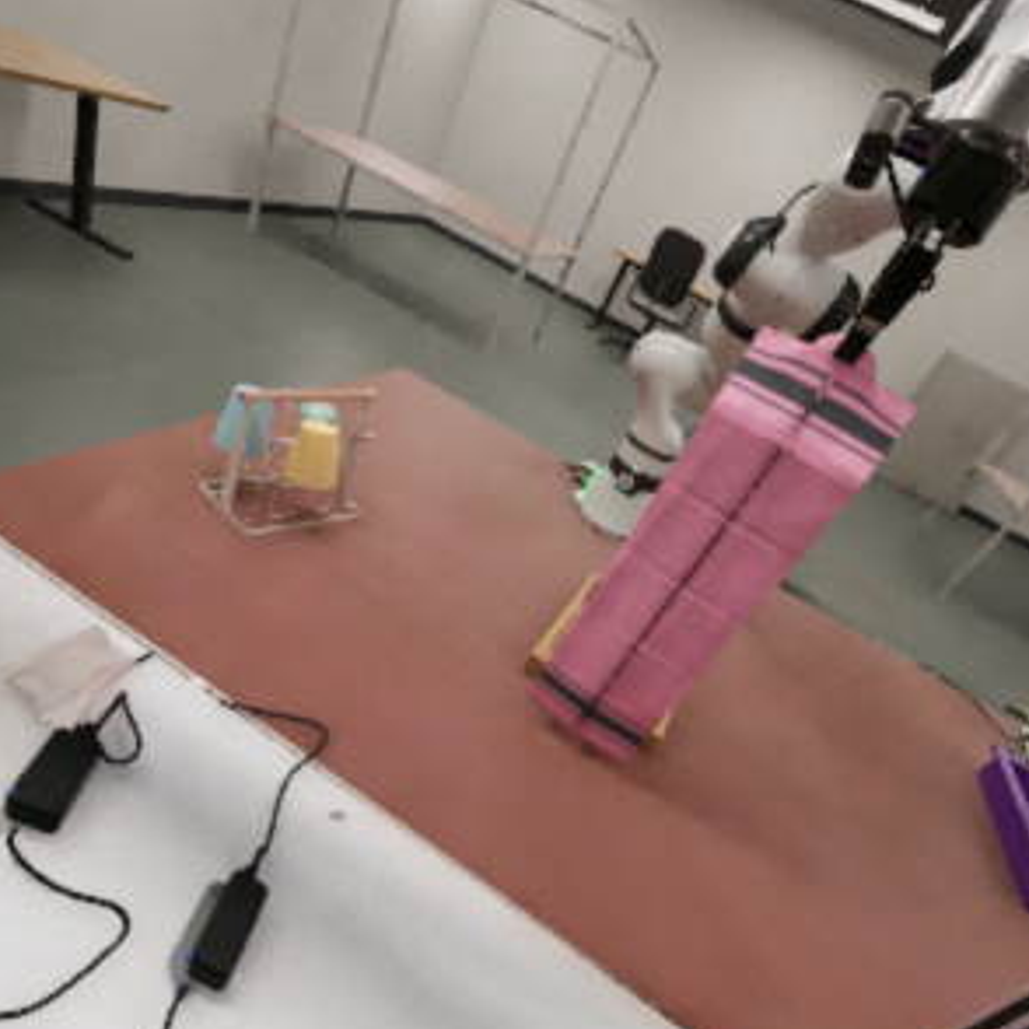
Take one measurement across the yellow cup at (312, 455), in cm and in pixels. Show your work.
True span ≈ 9.7 cm
Opposite edges: (308, 489), (317, 420)
Span in pixels = √((317 − 308)² + (489 − 420)²) = 70 px
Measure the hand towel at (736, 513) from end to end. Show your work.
True span ≈ 51.3 cm
Opposite edges: (578, 738), (843, 363)
Span in pixels = √((843 − 578)² + (738 − 363)²) = 459 px
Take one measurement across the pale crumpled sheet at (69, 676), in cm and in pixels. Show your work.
True span ≈ 10.1 cm
Opposite edges: (35, 706), (108, 642)
Span in pixels = √((108 − 35)² + (706 − 642)²) = 97 px
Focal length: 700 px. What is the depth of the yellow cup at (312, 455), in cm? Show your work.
Distance from the camera = focal length × true span ÷ span in pixels = 700 × 9.7 ÷ 70 = 97.0 cm
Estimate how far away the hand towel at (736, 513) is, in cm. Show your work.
Distance from the camera = focal length × true span ÷ span in pixels = 700 × 51.3 ÷ 459 = 78.2 cm
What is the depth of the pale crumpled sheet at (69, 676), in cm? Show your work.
Distance from the camera = focal length × true span ÷ span in pixels = 700 × 10.1 ÷ 97 = 72.9 cm
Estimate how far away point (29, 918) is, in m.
0.534
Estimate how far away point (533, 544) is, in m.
1.325
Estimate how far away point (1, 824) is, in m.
0.578
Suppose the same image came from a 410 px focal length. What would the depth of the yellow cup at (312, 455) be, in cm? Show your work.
Distance from the camera = focal length × true span ÷ span in pixels = 410 × 9.7 ÷ 70 = 56.8 cm
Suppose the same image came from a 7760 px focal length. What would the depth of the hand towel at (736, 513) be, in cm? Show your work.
Distance from the camera = focal length × true span ÷ span in pixels = 7760 × 51.3 ÷ 459 = 867.3 cm
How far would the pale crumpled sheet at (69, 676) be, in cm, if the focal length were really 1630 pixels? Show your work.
Distance from the camera = focal length × true span ÷ span in pixels = 1630 × 10.1 ÷ 97 = 169.7 cm
